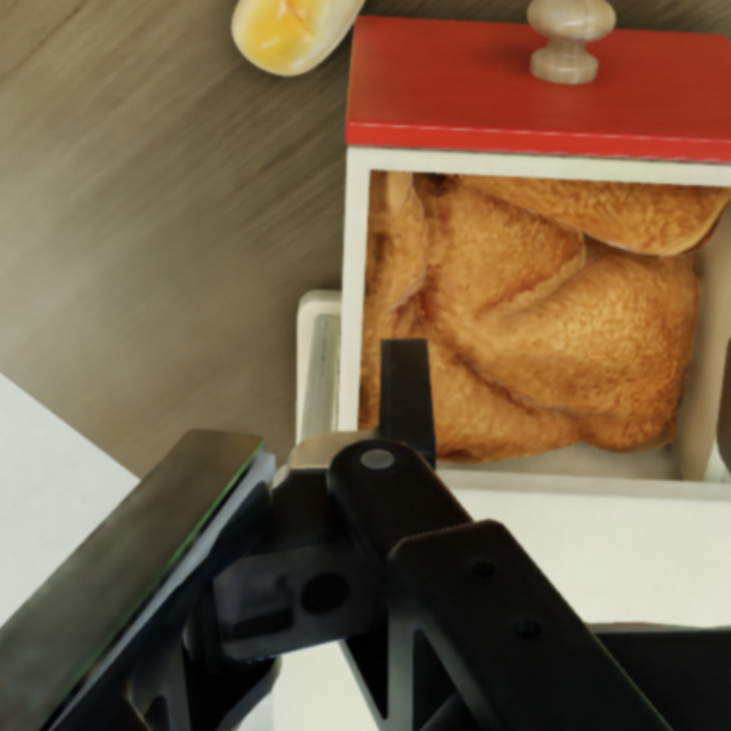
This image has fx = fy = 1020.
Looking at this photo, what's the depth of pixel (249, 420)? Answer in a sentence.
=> The depth of pixel (249, 420) is 41.3 centimetres.
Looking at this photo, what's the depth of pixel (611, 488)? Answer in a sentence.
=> The depth of pixel (611, 488) is 28.9 centimetres.
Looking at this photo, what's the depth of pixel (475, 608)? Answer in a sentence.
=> The depth of pixel (475, 608) is 9.1 centimetres.
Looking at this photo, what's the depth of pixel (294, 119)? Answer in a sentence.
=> The depth of pixel (294, 119) is 33.9 centimetres.
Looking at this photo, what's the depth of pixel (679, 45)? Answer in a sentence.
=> The depth of pixel (679, 45) is 29.8 centimetres.
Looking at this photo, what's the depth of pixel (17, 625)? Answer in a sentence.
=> The depth of pixel (17, 625) is 9.0 centimetres.
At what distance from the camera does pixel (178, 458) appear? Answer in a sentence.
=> Looking through the camera, pixel (178, 458) is about 11.6 centimetres away.
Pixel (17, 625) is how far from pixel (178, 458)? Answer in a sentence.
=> The distance separating pixel (178, 458) and pixel (17, 625) is roughly 3.0 centimetres.
